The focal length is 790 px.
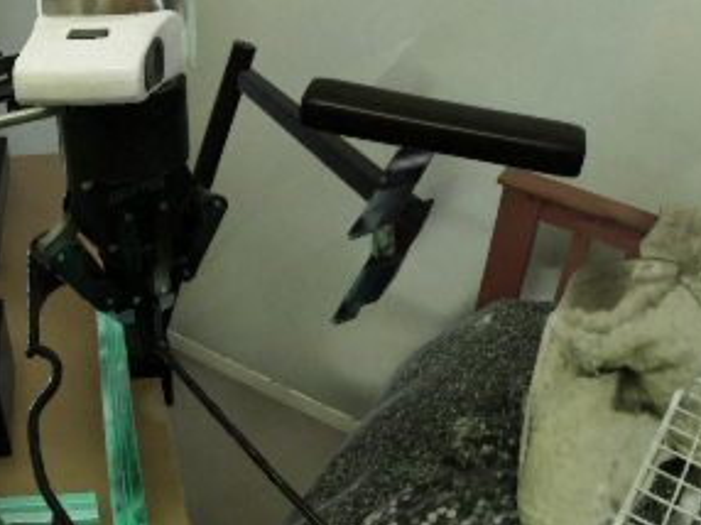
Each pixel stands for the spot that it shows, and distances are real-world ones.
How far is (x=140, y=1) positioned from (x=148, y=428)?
2.356 feet

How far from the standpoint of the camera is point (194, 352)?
225.7 centimetres

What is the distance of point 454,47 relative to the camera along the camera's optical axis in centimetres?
146.9

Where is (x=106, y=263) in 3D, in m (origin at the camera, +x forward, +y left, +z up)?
(0.462, 0.147, -0.002)

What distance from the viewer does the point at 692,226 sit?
3.707 ft

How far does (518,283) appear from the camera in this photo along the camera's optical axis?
1430 millimetres

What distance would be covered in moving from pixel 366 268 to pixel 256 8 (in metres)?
1.288

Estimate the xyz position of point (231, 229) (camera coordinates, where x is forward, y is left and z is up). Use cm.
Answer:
(197.6, 30.0, 8.3)

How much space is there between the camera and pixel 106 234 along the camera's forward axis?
1.425 ft

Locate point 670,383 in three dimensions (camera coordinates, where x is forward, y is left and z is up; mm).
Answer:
(928, -399, -156)

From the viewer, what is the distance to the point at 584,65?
136.0cm

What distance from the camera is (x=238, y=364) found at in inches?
86.36

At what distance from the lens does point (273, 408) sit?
2137 millimetres

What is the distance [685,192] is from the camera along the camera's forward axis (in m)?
1.371
